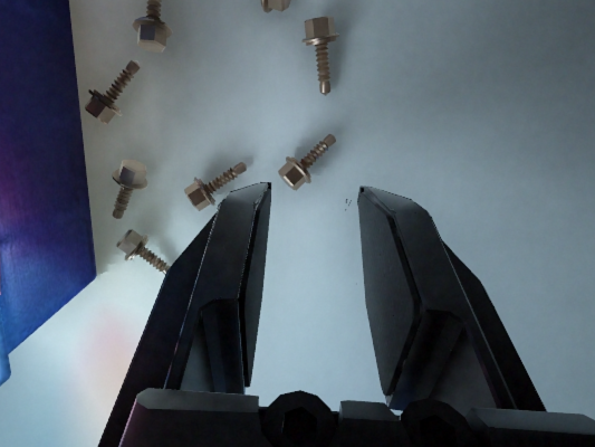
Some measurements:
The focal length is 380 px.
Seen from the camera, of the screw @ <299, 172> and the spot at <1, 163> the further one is the screw @ <299, 172>.
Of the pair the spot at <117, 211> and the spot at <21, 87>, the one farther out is the spot at <117, 211>.
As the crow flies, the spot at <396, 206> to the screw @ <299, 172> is 4 cm.
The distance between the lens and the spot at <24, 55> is 9 cm.
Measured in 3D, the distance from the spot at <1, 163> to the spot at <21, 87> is 2 cm.
